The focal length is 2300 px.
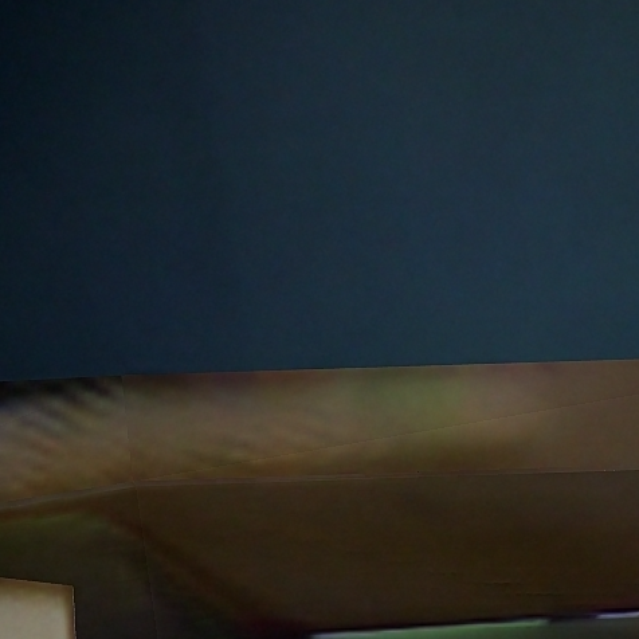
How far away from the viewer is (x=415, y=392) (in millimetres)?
1138

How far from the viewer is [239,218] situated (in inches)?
74.19

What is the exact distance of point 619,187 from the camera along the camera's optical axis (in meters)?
1.905

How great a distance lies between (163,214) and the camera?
6.181ft

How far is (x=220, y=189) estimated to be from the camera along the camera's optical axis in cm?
189.4

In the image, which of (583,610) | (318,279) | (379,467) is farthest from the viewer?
(318,279)

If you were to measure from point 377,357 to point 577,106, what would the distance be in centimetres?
28.6

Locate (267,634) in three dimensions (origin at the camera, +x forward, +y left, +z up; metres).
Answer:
(1.362, 0.030, -0.186)

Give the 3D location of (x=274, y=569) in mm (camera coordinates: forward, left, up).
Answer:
(1243, 24, -135)

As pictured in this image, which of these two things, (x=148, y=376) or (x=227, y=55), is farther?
(x=227, y=55)

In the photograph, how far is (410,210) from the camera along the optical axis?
189.1 centimetres

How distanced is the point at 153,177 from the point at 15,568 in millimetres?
752

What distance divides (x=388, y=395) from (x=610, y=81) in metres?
0.867

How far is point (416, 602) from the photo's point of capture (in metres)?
1.312

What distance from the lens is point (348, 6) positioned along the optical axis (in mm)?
1966

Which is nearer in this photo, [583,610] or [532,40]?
[583,610]

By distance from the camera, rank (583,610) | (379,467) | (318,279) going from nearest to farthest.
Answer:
(379,467), (583,610), (318,279)

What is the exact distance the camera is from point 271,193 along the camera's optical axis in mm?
1894

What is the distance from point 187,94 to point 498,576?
2.505ft

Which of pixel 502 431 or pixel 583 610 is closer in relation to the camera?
pixel 502 431

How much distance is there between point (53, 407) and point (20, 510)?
5.8 cm

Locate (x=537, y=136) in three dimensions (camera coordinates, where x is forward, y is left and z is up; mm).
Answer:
(1921, -182, 153)

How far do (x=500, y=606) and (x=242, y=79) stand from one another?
0.729 m
